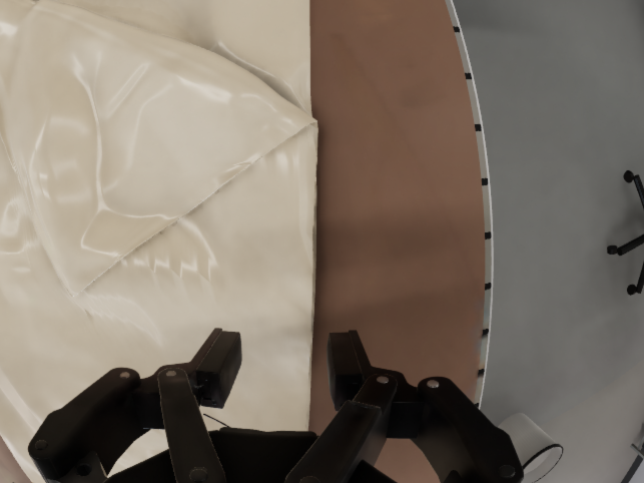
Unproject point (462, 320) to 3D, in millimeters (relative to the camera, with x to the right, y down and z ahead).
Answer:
(107, 60, 218)

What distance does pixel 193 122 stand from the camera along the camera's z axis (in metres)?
0.161

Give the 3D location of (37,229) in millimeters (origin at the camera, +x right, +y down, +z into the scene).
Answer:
(-217, -6, 168)

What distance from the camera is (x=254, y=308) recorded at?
195mm

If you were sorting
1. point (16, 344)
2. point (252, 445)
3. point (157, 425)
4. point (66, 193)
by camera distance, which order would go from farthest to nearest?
1. point (16, 344)
2. point (66, 193)
3. point (157, 425)
4. point (252, 445)

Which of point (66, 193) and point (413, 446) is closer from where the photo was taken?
point (66, 193)

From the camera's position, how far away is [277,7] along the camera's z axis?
0.169 m

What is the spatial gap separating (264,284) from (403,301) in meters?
0.096

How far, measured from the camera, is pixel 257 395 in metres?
0.217

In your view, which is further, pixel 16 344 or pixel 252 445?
pixel 16 344

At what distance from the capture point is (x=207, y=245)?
0.190 meters

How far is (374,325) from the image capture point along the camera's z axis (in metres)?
0.214

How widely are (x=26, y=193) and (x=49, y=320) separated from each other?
0.113m

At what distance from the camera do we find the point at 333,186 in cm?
19.7

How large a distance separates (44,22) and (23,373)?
1.150 ft

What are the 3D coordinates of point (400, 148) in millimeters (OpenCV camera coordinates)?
(52, -60, 195)

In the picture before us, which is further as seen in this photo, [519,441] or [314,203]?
[519,441]

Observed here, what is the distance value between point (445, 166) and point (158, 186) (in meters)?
0.192

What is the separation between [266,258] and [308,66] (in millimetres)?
127

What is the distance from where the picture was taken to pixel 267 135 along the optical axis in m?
0.170

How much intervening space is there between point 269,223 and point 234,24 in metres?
0.134

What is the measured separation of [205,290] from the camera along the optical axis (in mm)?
190

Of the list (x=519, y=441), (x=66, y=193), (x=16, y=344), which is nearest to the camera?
(x=66, y=193)
